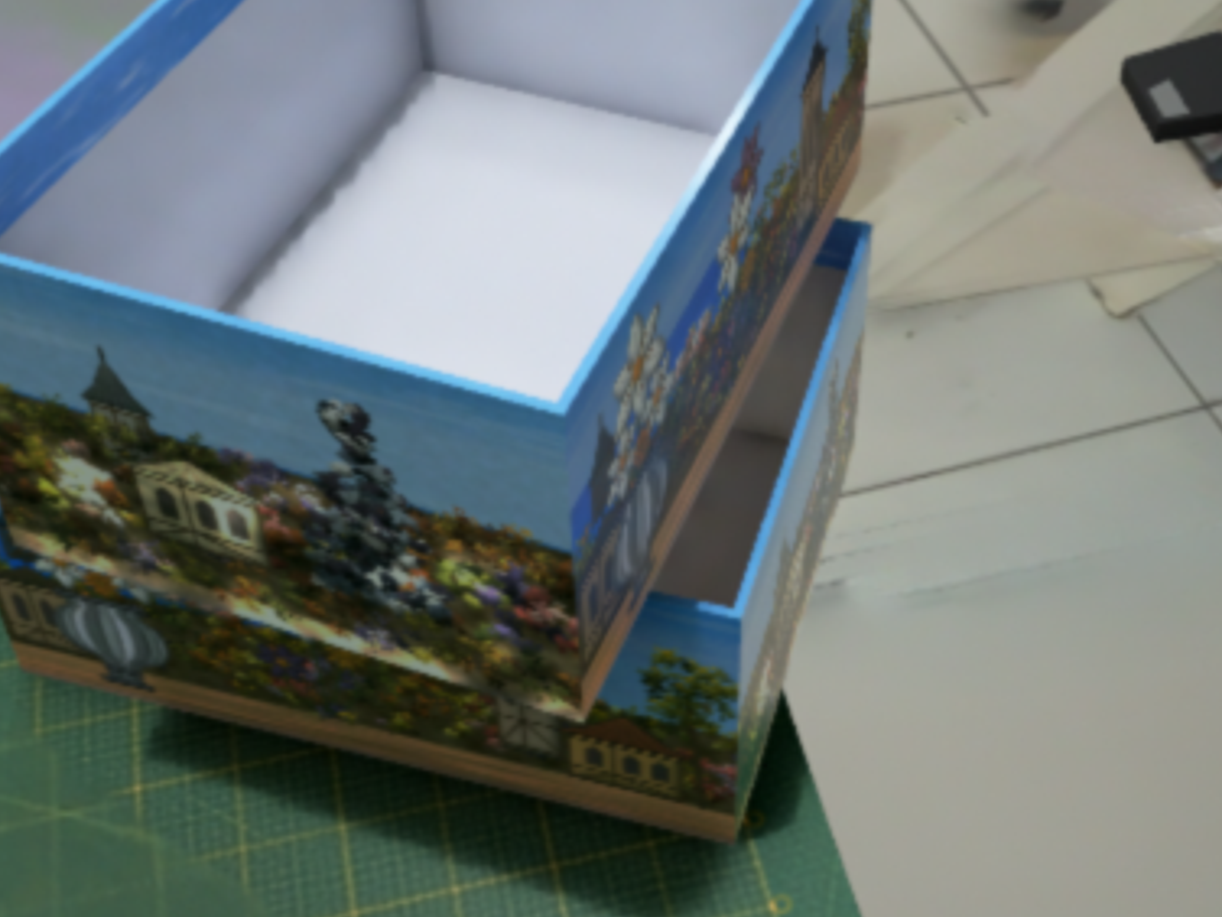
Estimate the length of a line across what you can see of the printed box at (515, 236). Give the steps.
Real size ≈ 17.7 cm
Edge pixels: (55, 92), (783, 320)
Size in pixels = √((783 - 55)² + (320 - 92)²) = 763 px
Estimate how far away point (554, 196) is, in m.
0.52
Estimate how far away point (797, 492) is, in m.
0.46
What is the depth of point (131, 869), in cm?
46.2
